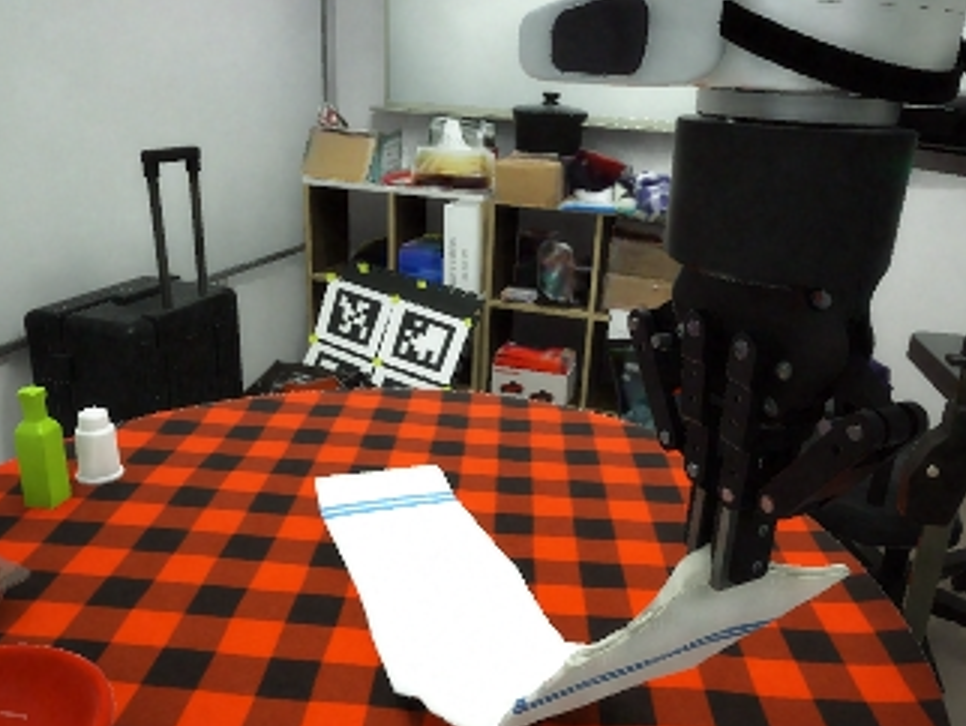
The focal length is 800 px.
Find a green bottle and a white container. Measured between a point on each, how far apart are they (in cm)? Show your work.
Green bottle: pixel (40, 436), depth ≈ 74.5 cm
White container: pixel (100, 451), depth ≈ 81.7 cm
Offset in the image plane ≈ 2.7 cm
Depth offset = 81.7 - 74.5 = 7.2 cm
Total distance = sqrt(offset in the image plane^2 + depth offset^2) = sqrt(2.7^2 + 7.2^2) = 7.7 cm
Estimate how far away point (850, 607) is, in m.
0.699
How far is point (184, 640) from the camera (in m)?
0.608
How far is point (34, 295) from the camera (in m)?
1.761
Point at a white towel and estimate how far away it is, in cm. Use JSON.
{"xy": [439, 622], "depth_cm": 63.8}
